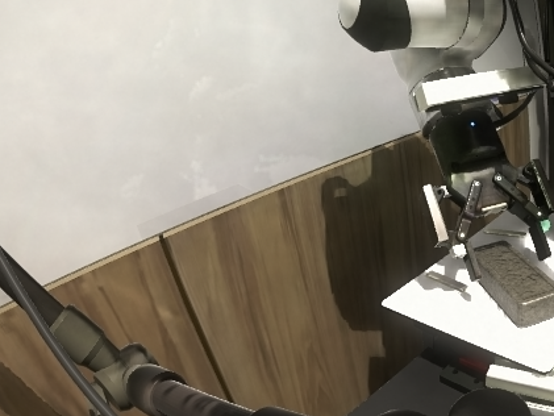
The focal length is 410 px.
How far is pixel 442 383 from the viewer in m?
0.360

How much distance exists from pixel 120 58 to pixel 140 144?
109 millimetres

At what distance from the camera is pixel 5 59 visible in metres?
0.389

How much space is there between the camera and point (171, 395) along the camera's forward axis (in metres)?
0.164

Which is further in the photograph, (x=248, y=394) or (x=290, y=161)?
(x=248, y=394)

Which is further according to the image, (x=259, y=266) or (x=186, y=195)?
(x=259, y=266)

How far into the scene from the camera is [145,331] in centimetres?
54.2

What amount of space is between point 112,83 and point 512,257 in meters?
0.496

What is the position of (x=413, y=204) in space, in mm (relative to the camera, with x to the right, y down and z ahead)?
(257, -8, 752)

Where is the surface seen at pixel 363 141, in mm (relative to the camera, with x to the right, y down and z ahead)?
(140, -109, 661)

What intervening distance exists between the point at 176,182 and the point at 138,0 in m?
0.238

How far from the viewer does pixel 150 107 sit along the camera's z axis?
48.9 cm

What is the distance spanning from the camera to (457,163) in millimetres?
400

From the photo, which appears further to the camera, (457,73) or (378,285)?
(378,285)

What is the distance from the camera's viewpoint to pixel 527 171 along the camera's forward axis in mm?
380

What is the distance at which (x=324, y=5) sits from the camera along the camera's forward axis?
573mm

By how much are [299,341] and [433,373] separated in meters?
0.333

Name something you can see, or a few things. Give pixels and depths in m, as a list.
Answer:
- grey rectangular block (524, 308): 0.312 m
